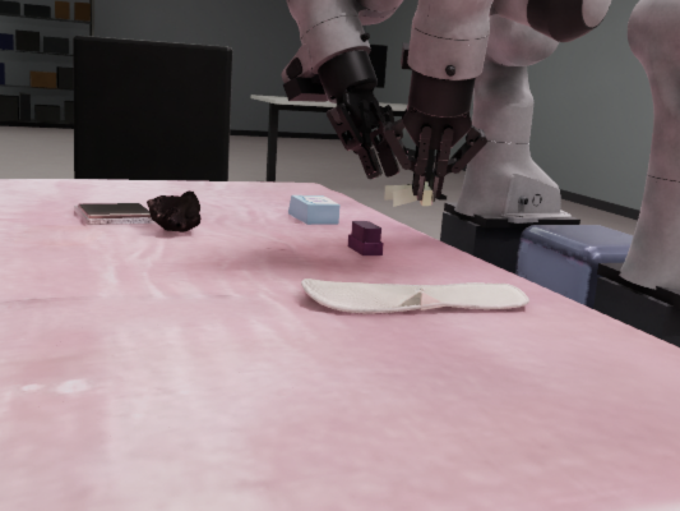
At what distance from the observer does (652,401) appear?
66.7 cm

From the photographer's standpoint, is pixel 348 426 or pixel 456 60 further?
pixel 456 60

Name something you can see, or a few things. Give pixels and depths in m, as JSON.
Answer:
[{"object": "digital scale", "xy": [115, 211], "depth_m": 1.249}, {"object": "purple block", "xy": [362, 240], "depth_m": 1.135}, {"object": "white slipper", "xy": [332, 299], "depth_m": 0.861}]

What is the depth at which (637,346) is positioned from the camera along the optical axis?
81.0cm

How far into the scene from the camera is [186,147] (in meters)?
2.269

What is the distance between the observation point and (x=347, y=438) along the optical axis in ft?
1.848

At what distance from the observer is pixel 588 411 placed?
637 millimetres

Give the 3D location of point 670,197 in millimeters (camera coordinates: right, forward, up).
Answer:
(421, 1003, 74)

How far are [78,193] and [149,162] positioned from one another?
81.6 centimetres

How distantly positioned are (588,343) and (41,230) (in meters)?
0.778

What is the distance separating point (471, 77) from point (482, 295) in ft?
0.831

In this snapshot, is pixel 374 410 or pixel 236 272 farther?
pixel 236 272

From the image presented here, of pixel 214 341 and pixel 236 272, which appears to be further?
pixel 236 272

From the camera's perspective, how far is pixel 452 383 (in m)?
0.678

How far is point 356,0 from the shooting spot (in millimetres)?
1118

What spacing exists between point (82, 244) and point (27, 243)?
0.229ft

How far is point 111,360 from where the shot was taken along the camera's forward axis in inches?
26.78

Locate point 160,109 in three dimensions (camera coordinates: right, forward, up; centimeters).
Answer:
(-50.6, 224.5, 41.1)
